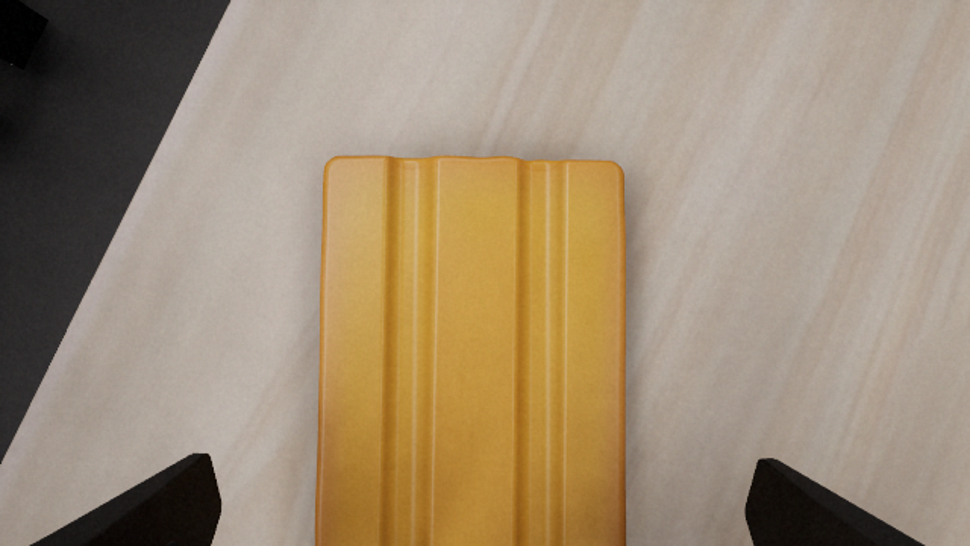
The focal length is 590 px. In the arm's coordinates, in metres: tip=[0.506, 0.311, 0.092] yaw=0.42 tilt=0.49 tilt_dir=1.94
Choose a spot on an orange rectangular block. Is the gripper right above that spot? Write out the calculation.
Orange rectangular block: pixel (522, 364)
Where the gripper would land: (481, 449)
Error right in the image ≈ 0.009 m
Error up in the image ≈ 0.019 m
Image right, in the arm's axes = (cos(yaw), sin(yaw)) = (cos(0.42), sin(0.42)) = (0.913, 0.408)
Image up, in the arm's axes = (-sin(yaw), cos(yaw)) = (-0.408, 0.913)
Move = error right * image right + error up * image up = 0.009 * (0.913, 0.408) + 0.019 * (-0.408, 0.913) = (0.000, 0.021) m
Target = tip + move = (0.506, 0.311) + (0.000, 0.021) = (0.506, 0.332) m
Distance to move = sqrt(0.000^2 + 0.021^2) = 0.021 m
Lined up (within 0.02 m)? 0.021 >= 0.02, so no
